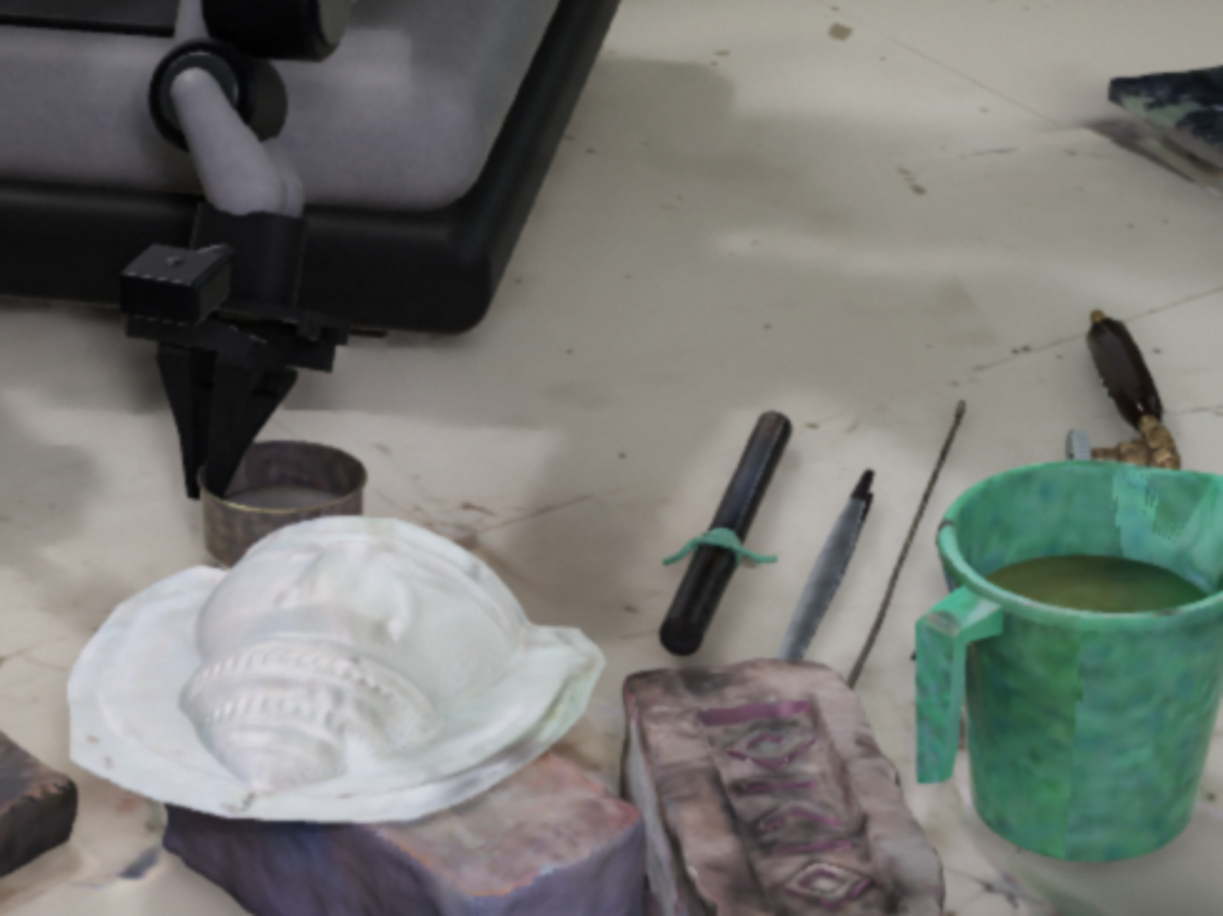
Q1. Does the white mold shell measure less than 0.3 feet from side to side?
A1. no

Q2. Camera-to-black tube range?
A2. Roughly 7.4 feet from the viewpoint.

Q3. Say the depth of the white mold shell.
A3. Close to 6.7 feet.

